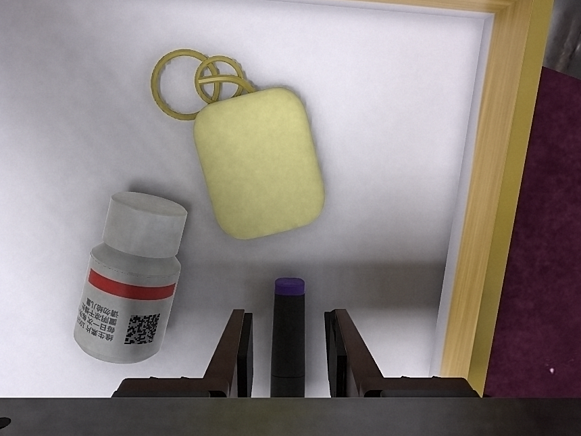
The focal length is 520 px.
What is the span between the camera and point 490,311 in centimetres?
19.6

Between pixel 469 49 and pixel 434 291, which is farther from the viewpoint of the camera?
pixel 434 291

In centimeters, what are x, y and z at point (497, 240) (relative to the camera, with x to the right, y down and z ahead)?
(7.5, 0.8, 19.1)

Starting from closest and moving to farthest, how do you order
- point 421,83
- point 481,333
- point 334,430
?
point 334,430
point 481,333
point 421,83

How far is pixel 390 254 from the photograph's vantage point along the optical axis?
9.17 inches

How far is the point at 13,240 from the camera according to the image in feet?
0.744

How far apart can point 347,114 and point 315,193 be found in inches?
1.60

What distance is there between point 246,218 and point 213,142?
1.26 inches

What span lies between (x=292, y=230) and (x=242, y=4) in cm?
9.7

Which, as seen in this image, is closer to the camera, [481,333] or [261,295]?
[481,333]

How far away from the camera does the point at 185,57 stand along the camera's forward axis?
21.4 centimetres

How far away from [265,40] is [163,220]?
8.5 centimetres

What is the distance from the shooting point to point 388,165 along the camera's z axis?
225 mm

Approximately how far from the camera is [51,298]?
23.3 cm

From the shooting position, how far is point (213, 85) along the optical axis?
216 mm

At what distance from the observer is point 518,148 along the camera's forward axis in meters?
0.185

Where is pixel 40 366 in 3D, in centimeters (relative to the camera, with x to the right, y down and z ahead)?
(-11.5, 6.8, 23.9)
